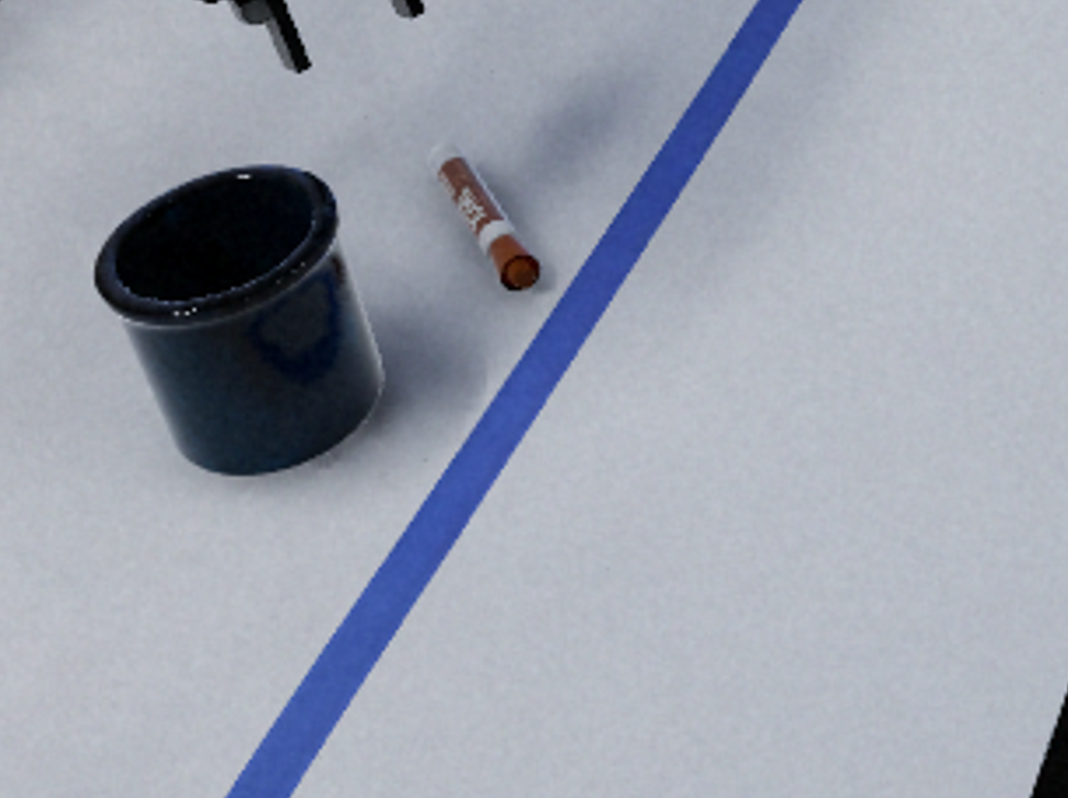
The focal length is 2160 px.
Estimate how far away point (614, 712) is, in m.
0.743
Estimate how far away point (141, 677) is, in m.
0.818
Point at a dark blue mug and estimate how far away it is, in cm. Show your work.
Position in the image: (253, 320)
Endpoints: (184, 182), (321, 454)
Size in pixels = √((321 - 184)² + (454 - 182)²) = 305 px
Physical size ≈ 13.1 cm
Depth = focal length × physical size / size in pixels = 2160 × 13.1 / 305 = 92.8 cm
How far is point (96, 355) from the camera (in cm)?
100.5
